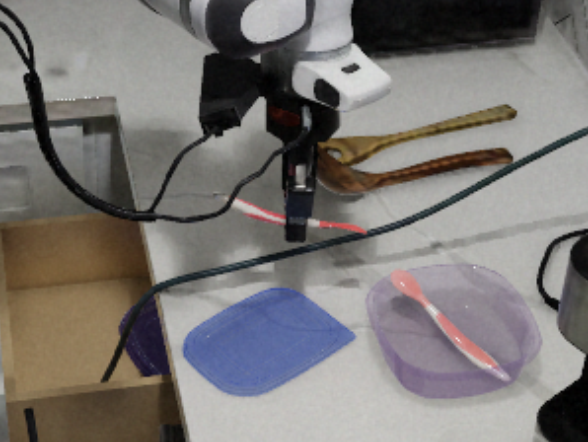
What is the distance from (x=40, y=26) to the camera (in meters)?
1.991

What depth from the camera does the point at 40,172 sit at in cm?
193.4

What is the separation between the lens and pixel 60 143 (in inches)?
75.26

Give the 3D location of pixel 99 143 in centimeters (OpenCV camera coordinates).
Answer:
(-26.0, -10.4, 194.7)

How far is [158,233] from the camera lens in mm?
1655

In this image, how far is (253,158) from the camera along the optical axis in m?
1.775

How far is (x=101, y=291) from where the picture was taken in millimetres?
1875

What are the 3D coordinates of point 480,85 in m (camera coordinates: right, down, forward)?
(0.247, -0.179, 1.925)

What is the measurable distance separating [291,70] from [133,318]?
37.6 cm

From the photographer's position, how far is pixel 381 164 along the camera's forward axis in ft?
5.832

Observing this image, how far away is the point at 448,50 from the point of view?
1.992m

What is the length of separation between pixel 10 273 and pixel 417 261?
0.539 metres

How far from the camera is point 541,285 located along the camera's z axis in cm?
159.1

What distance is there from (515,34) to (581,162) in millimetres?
266

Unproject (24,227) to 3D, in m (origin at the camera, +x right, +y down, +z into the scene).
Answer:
(-0.334, 0.008, 1.808)

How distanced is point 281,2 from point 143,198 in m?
0.476
